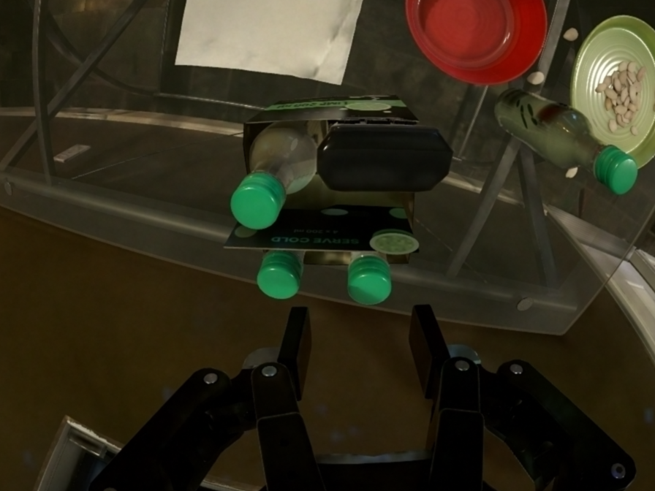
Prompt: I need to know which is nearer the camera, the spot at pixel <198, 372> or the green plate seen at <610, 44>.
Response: The spot at pixel <198, 372>.

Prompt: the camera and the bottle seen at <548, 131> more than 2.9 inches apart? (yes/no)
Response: Yes.

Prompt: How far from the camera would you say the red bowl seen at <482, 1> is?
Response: Approximately 7.6 inches.

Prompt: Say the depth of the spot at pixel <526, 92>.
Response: Approximately 8.4 inches.

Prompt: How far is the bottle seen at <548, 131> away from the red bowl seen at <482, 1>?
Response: Approximately 5.6 inches.

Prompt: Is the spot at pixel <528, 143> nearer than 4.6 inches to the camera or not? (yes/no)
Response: No.

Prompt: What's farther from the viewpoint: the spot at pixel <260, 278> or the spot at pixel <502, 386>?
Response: The spot at pixel <260, 278>.

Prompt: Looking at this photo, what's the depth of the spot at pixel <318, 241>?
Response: Approximately 6.7 inches.

